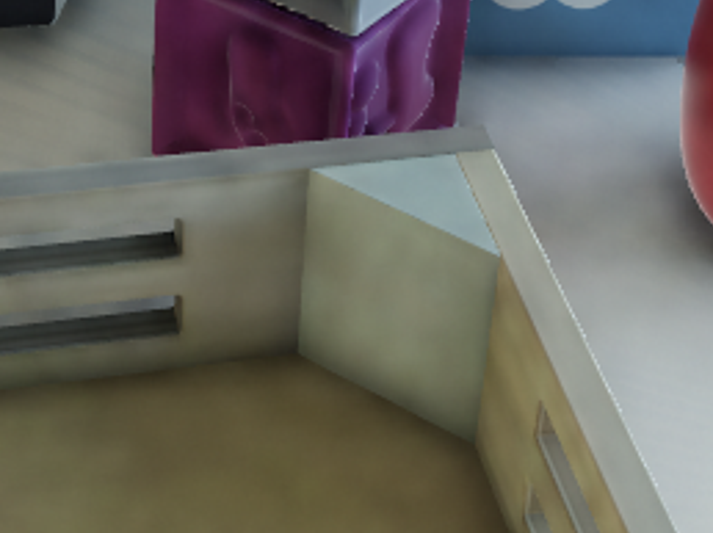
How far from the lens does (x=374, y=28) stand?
41.4 centimetres

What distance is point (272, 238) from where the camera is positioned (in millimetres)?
384

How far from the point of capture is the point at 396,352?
15.28 inches

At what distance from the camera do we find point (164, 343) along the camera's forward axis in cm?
39.6

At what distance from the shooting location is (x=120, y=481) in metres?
0.377

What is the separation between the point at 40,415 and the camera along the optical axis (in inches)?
15.30

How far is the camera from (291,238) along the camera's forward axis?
1.263 feet

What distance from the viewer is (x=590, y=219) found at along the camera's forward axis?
0.454m

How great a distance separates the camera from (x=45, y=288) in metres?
0.378

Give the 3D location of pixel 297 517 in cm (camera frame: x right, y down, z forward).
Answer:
(-1.1, 4.8, 37.2)
